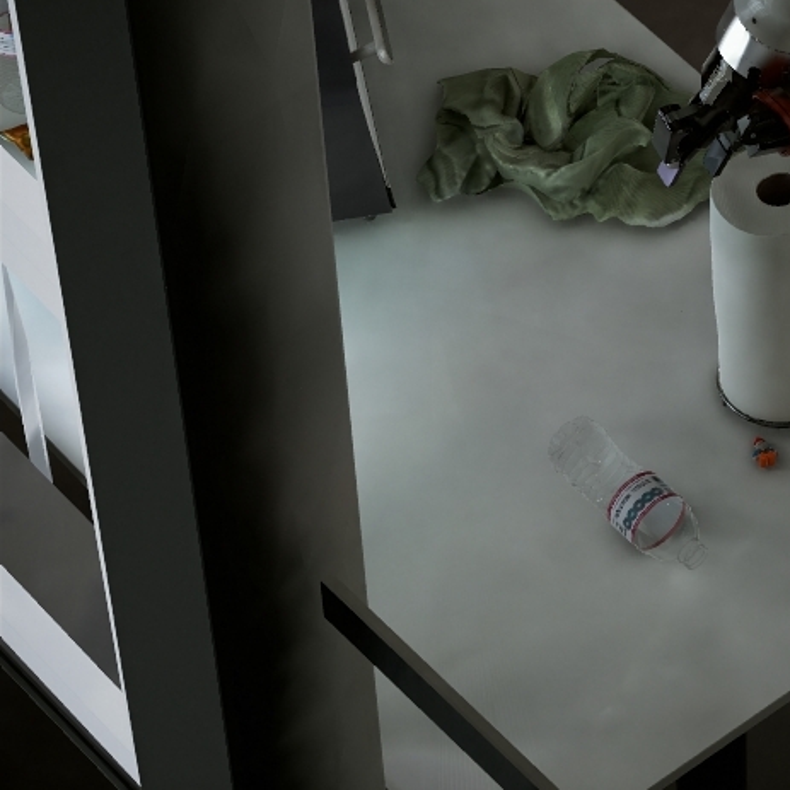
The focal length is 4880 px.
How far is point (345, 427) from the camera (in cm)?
392.4
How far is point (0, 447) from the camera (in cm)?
466.4
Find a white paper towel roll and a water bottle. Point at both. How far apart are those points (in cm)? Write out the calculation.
White paper towel roll: pixel (773, 277), depth: about 453.7 cm
Water bottle: pixel (654, 504), depth: about 457.1 cm
Offset across the image: about 24.0 cm
Depth offset = 457.1 - 453.7 = 3.4 cm
Straight-line distance = sqrt(offset across the image^2 + depth offset^2) = sqrt(24.0^2 + 3.4^2) = 24.2 cm
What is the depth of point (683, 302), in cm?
481.6
